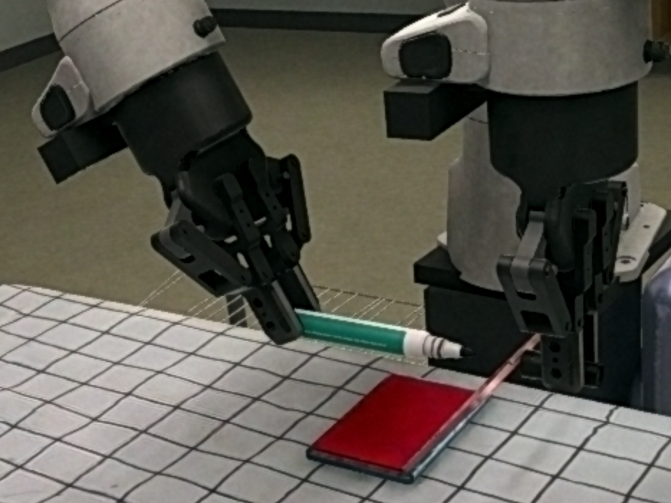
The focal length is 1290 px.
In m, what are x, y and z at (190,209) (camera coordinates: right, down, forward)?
(-0.084, -0.024, 0.742)

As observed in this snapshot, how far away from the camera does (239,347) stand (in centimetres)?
104.7

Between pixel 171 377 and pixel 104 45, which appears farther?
pixel 171 377

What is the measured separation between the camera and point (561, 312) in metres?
0.663

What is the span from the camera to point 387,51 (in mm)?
666

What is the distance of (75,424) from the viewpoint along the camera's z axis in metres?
0.952

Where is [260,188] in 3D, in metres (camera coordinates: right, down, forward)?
(-0.045, -0.038, 0.776)

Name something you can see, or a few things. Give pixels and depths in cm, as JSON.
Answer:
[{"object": "green marker", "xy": [369, 332], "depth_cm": 75.3}]

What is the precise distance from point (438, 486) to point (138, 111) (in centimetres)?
31.0

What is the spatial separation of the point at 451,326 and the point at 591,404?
224mm

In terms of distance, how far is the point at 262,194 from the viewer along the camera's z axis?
775 millimetres

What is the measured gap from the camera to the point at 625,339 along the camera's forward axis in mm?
1155

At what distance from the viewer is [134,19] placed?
720 mm

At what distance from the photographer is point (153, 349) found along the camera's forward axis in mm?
1058

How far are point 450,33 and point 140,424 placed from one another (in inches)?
16.99

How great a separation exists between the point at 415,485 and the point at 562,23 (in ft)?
1.159
